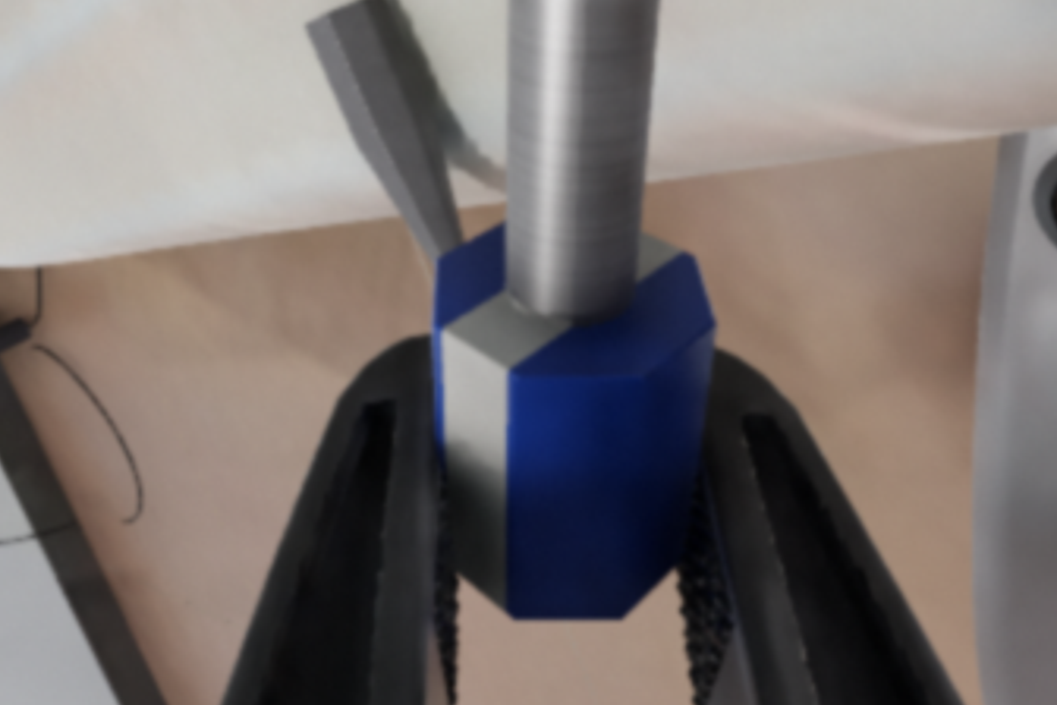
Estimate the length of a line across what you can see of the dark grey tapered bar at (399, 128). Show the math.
Real size ≈ 1.9 cm
Edge pixels: (356, 147), (433, 114)
Apparent size = √((433 − 356)² + (147 − 114)²) = 84 px
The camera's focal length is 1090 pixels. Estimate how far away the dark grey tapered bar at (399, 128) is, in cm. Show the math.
Depth = focal length × real size / apparent size = 1090 × 1.9 / 84 = 24.7 cm
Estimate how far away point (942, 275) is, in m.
0.663
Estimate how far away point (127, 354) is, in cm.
174.5
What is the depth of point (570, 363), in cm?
6.9
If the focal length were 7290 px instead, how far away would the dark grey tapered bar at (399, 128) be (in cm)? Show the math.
Depth = focal length × real size / apparent size = 7290 × 1.9 / 84 = 164.9 cm
